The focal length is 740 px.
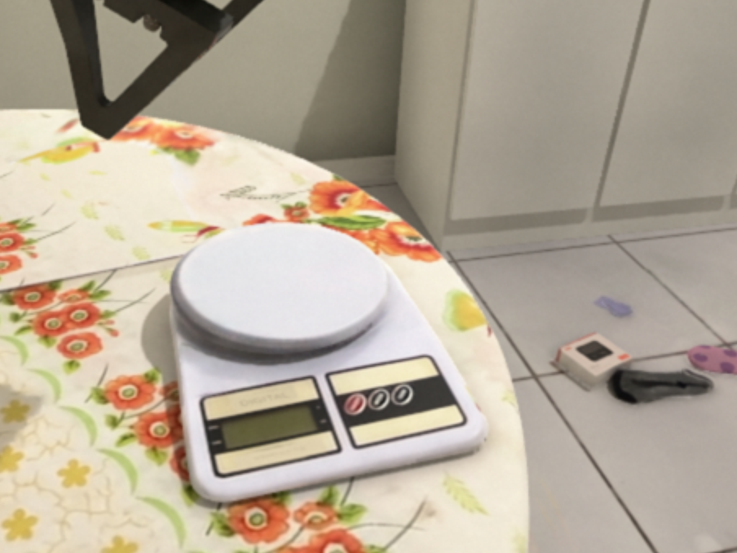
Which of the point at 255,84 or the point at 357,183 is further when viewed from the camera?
the point at 357,183

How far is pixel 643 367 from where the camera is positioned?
1555 millimetres

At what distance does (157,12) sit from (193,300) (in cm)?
23.0

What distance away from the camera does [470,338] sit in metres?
0.485

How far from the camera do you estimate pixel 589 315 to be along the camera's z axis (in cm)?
170.2

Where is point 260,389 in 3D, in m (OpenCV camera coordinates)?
(-0.061, 0.063, 0.408)

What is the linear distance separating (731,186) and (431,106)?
833 mm

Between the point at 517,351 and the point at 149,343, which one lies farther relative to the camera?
the point at 517,351

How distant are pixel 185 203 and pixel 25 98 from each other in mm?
1496

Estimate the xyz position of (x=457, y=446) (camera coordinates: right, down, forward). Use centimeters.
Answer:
(4.7, 9.0, 39.4)

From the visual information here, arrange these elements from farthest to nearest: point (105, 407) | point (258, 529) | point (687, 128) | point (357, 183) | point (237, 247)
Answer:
point (357, 183) > point (687, 128) > point (237, 247) > point (105, 407) > point (258, 529)

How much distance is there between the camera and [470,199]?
1820mm

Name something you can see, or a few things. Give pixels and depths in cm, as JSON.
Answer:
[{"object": "white kitchen scale", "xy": [255, 371], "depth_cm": 41.8}, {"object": "small white box", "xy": [586, 366], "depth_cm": 149.4}]

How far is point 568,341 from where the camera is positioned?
5.304 feet

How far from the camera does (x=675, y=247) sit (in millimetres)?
1979

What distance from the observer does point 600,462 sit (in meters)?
1.327

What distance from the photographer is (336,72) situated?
2.046 metres

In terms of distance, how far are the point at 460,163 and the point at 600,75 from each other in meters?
0.369
